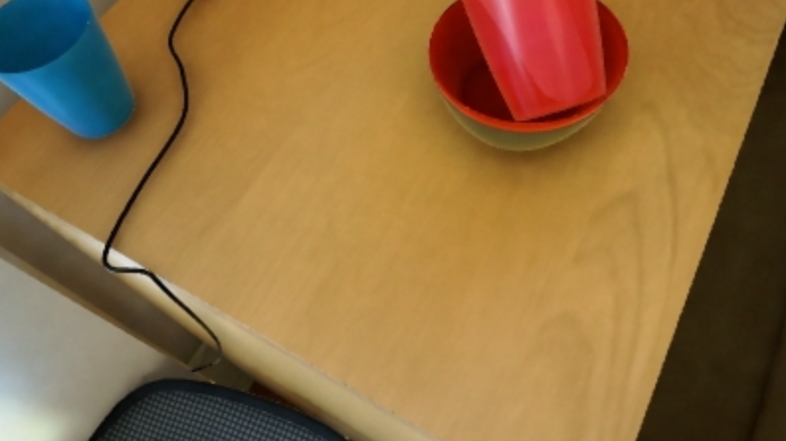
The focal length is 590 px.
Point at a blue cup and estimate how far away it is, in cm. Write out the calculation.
Position in the image: (22, 34)
Endpoints: (31, 103), (96, 19)
Apparent size = √((96 − 31)² + (103 − 19)²) = 106 px
Physical size ≈ 7.0 cm
Distance = focal length × physical size ÷ apparent size = 590 × 7.0 ÷ 106 = 39.0 cm
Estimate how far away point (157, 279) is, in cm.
37.3
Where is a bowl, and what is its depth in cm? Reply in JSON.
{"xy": [503, 135], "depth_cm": 34.8}
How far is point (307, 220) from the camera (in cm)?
38.1
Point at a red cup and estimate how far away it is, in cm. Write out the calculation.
Position in the image: (507, 16)
Endpoints: (484, 55), (597, 17)
Apparent size = √((597 − 484)² + (55 − 17)²) = 119 px
Physical size ≈ 6.6 cm
Distance = focal length × physical size ÷ apparent size = 590 × 6.6 ÷ 119 = 32.7 cm
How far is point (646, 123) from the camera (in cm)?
38.7
